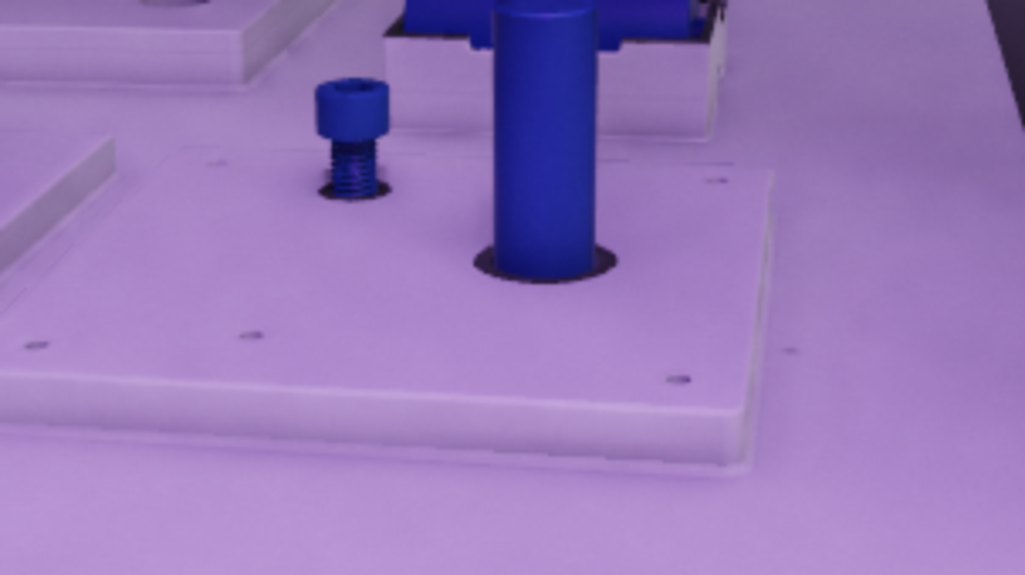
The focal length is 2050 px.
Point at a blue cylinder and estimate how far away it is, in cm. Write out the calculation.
Location: (532, 55)
Edge pixels: (493, 135), (594, 135)
Span in the image = 594 − 493 = 101 px
Real span ≈ 1.5 cm
Distance = focal length × real span ÷ span in the image = 2050 × 1.5 ÷ 101 = 30.4 cm
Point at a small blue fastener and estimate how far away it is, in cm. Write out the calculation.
Location: (350, 106)
Edge pixels: (351, 78), (351, 195)
Span in the image = 195 − 78 = 117 px
Real span ≈ 2.0 cm
Distance = focal length × real span ÷ span in the image = 2050 × 2.0 ÷ 117 = 35.0 cm
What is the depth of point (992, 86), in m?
0.444
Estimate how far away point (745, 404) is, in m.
0.265
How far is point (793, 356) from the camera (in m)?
0.302
